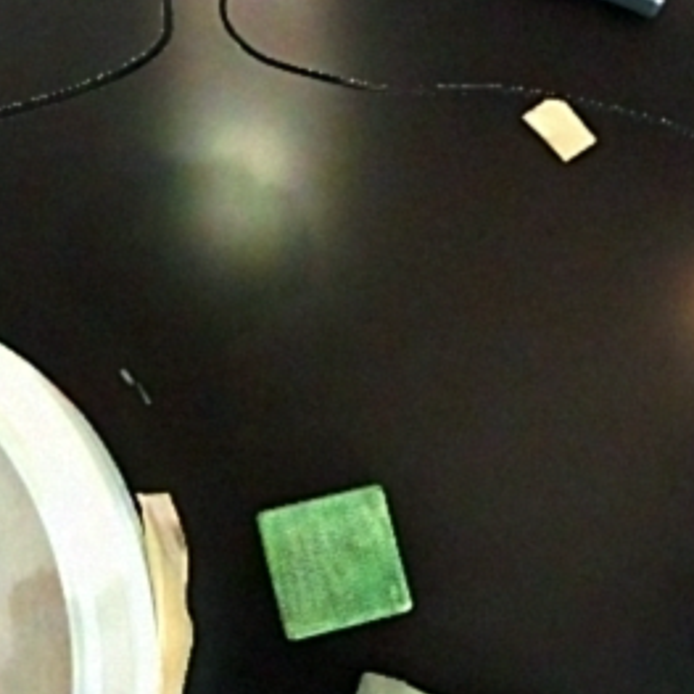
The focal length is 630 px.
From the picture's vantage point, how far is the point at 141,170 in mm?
196

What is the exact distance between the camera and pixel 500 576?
161 millimetres

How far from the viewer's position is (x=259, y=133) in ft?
0.663

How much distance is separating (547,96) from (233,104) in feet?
0.359

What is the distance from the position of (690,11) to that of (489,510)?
255mm

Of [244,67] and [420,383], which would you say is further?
[244,67]

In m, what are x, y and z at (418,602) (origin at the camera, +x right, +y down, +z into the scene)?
(0.019, 0.067, 0.157)

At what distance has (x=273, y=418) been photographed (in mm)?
172

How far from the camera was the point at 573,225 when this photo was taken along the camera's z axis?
198 millimetres

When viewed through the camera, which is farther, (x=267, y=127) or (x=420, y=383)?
(x=267, y=127)

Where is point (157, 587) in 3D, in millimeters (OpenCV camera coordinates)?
(-49, 59, 146)

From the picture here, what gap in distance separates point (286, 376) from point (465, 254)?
0.216 ft

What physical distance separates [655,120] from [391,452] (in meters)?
0.163

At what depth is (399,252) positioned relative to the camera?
7.48 inches

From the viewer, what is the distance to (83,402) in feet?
0.559

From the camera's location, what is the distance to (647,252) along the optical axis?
197 mm

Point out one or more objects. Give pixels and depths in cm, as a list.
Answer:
- green block (341, 539): 13.4 cm

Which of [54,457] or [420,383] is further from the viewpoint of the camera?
[420,383]
